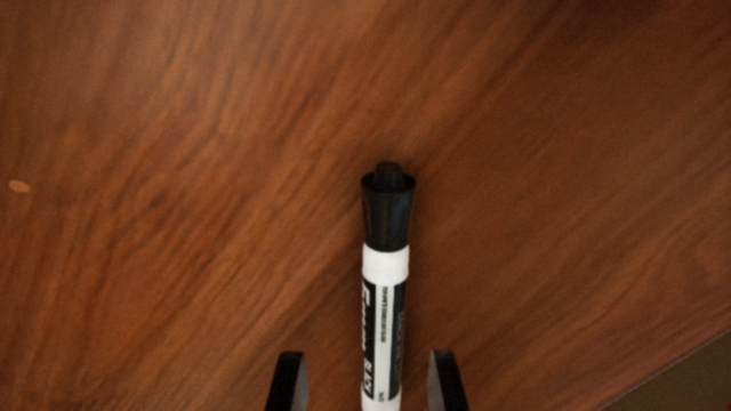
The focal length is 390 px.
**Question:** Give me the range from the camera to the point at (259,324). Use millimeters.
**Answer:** Close to 169 millimeters.

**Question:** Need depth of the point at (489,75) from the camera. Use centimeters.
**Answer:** Its depth is about 11.8 centimeters.

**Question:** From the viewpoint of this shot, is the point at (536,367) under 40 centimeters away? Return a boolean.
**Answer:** True

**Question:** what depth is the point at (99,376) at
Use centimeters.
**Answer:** It's roughly 18.6 centimeters from the lens.

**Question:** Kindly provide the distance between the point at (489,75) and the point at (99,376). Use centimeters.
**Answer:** I'd say 21.7 centimeters.

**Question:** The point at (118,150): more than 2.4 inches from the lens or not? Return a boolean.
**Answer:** True

